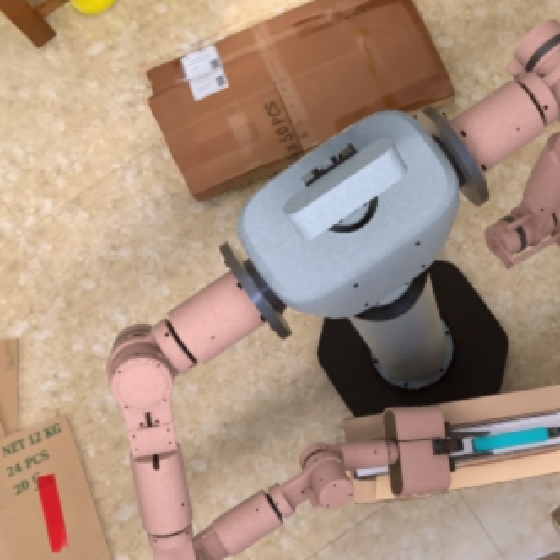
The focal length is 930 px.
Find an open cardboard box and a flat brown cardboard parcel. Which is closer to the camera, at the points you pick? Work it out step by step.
Open cardboard box: at (461, 419), depth: about 174.3 cm
Flat brown cardboard parcel: at (387, 49), depth: about 255.4 cm
Compare the depths: 174.3 < 255.4
Answer: open cardboard box
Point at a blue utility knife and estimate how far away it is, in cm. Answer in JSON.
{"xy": [490, 442], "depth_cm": 167.8}
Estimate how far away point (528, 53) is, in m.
1.373
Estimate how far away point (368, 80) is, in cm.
254.0
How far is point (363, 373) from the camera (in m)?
2.403
